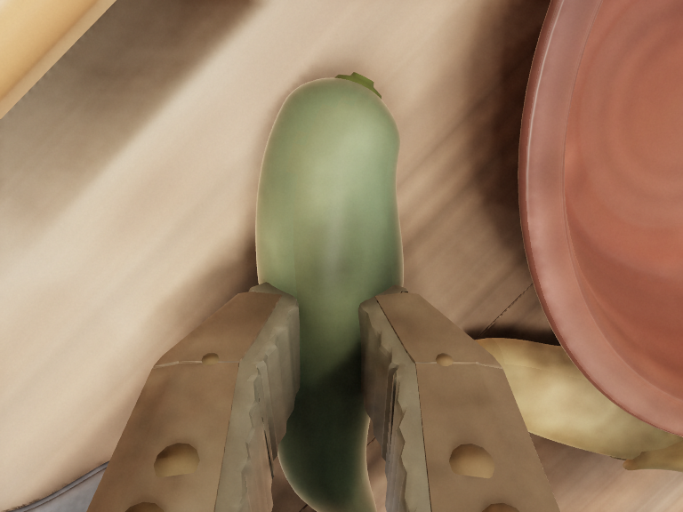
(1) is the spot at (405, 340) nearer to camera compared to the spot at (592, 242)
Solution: yes
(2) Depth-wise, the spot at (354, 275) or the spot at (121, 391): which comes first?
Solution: the spot at (354, 275)
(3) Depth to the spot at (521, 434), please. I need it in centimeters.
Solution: 10.0 centimeters
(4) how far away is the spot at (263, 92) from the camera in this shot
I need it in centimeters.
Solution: 16.2 centimeters
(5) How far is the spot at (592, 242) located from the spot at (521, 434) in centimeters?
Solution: 10.1 centimeters
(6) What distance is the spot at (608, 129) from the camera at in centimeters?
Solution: 18.0 centimeters
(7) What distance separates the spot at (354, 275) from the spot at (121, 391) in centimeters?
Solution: 9.2 centimeters
